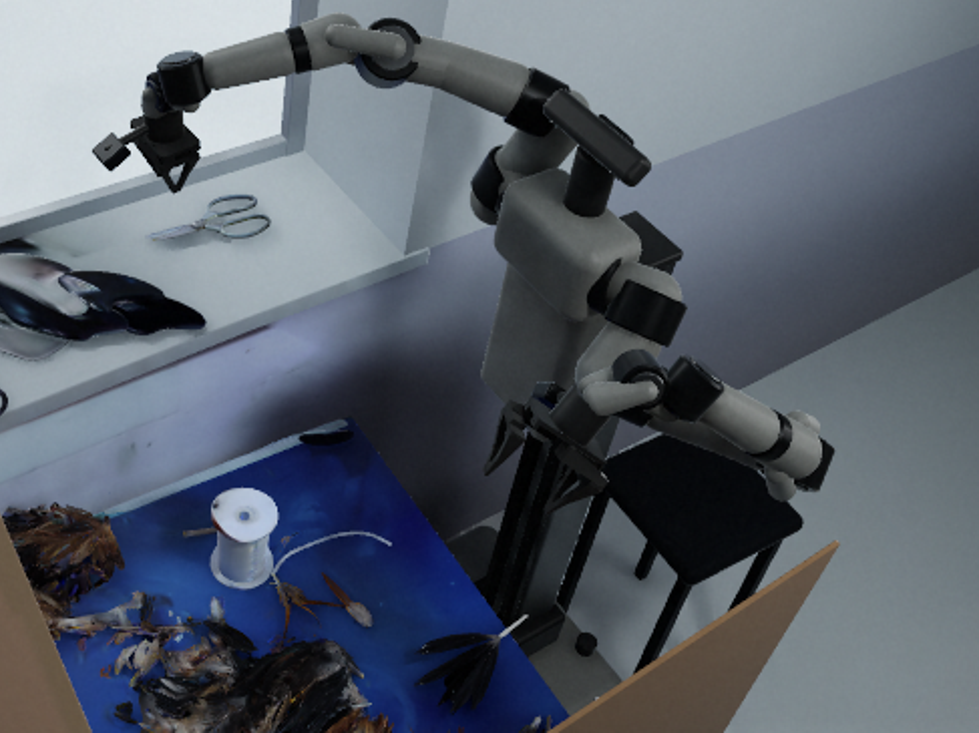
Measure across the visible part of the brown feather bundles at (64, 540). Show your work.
Actual span ≈ 13.7 cm
Opposite edges: (50, 506), (86, 592)
Span in pixels = √((86 - 50)² + (592 - 506)²) = 93 px
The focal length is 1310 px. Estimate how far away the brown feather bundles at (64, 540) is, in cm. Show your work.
Depth = focal length · actual span / span in pixels = 1310 · 13.7 / 93 = 193.0 cm
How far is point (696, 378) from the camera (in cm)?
149.5
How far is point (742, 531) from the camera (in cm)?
245.3
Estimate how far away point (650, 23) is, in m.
2.20
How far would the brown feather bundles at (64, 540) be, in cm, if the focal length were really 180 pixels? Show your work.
Depth = focal length · actual span / span in pixels = 180 · 13.7 / 93 = 26.5 cm
